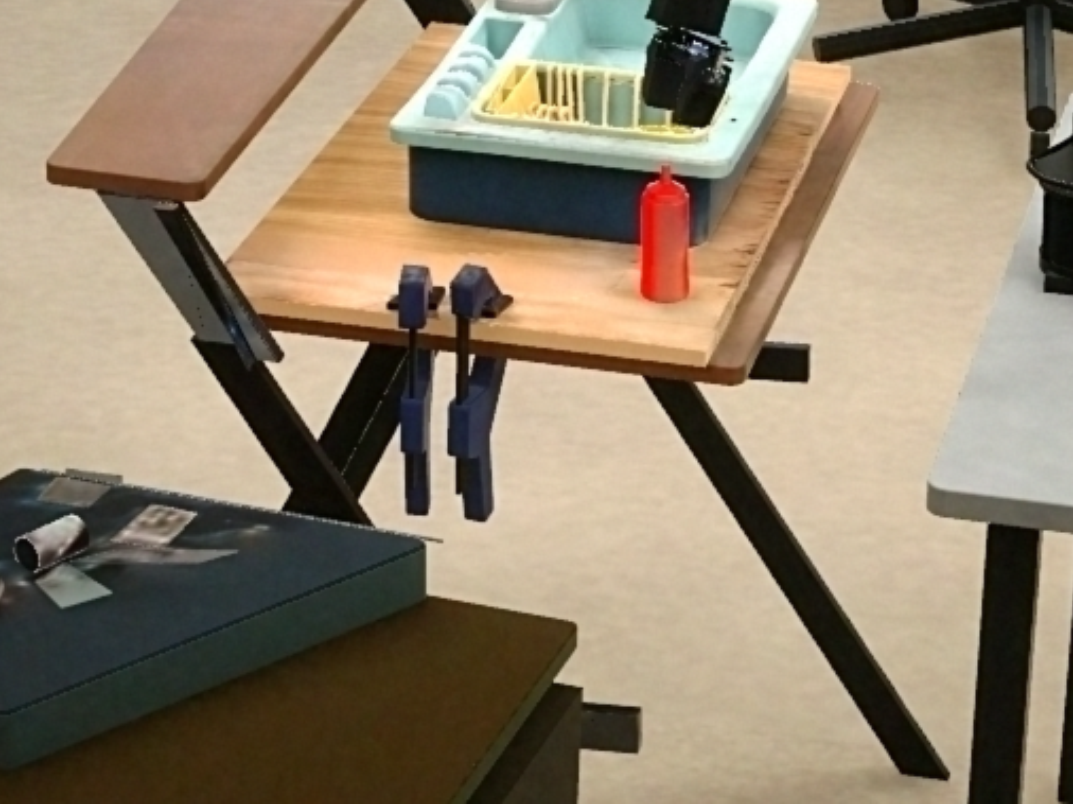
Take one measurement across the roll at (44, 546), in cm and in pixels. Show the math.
Physical size: about 5.0 cm
Edge pixels: (17, 559), (86, 527)
Apparent size = sqrt((86 - 17)^2 + (559 - 527)^2) = 76 px
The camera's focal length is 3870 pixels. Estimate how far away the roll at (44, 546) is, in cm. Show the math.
Distance = focal length * physical size / apparent size = 3870 * 5.0 / 76 = 254.6 cm
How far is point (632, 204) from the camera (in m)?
2.952
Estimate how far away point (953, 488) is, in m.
2.649
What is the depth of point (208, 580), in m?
2.559
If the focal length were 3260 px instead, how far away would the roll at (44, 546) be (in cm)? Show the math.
Distance = focal length * physical size / apparent size = 3260 * 5.0 / 76 = 214.5 cm
